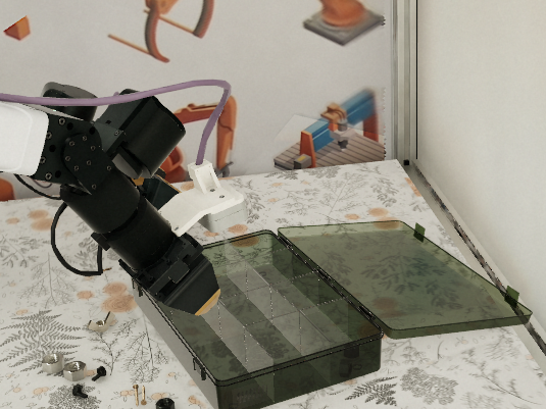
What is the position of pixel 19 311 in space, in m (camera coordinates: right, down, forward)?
(-0.314, 0.133, 1.323)

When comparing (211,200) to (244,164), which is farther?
(244,164)

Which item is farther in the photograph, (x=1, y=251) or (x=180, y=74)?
(x=180, y=74)

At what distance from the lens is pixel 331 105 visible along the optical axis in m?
1.739

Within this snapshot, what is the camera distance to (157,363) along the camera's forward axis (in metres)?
1.199

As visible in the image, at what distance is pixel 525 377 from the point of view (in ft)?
3.729

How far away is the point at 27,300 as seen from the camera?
134.9cm

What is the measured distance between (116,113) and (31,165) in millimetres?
122

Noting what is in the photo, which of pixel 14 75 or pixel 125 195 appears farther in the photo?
pixel 14 75

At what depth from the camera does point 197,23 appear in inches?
65.10

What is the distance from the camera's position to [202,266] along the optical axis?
103.6 cm

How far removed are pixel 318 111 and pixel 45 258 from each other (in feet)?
1.743

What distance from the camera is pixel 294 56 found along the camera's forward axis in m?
1.697

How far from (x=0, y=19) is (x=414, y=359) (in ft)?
2.767

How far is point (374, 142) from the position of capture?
69.94 inches

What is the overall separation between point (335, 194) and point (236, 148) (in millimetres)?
228

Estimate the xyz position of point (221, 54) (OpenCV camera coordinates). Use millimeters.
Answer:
(-81, -237, 1679)

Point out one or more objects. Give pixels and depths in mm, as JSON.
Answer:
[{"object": "green clear compartment container", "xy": [296, 287], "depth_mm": 1252}]
